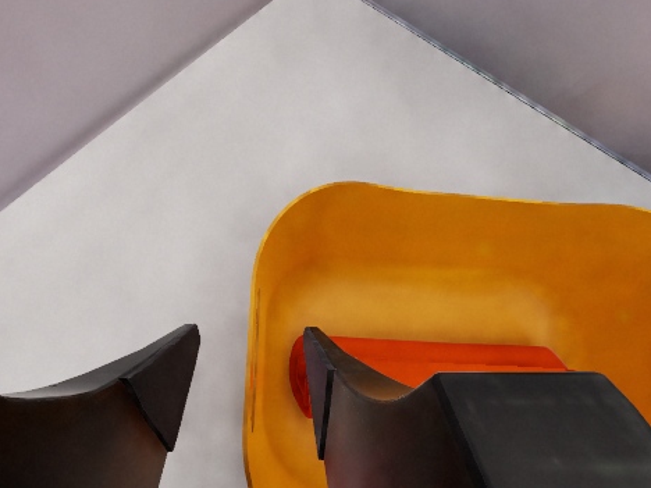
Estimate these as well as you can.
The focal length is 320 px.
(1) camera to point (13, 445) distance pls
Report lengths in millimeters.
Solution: Roughly 42 millimeters from the viewpoint.
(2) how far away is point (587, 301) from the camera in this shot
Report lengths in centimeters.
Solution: Around 31.4 centimeters.
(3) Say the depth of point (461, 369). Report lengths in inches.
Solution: Looks like 10.2 inches.
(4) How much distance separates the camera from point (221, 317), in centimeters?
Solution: About 26.9 centimeters.
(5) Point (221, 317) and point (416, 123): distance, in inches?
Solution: It comes to 12.5 inches.
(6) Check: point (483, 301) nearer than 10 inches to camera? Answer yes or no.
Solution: No.
